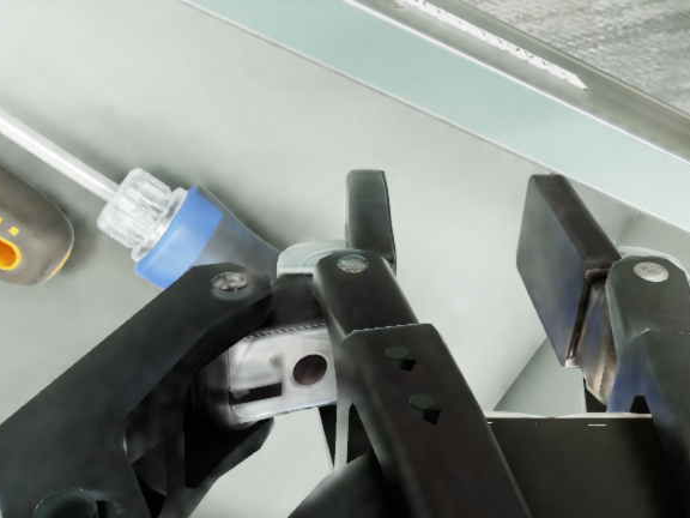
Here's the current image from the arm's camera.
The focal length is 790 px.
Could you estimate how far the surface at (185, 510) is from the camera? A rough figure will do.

approximately 11 cm

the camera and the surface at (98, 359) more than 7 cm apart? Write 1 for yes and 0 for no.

1

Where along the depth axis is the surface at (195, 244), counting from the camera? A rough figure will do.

approximately 25 cm

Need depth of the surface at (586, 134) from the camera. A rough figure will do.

approximately 19 cm

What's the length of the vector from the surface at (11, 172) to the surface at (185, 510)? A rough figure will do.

approximately 20 cm

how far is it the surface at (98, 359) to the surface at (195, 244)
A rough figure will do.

approximately 16 cm

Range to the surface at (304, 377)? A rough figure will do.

approximately 12 cm

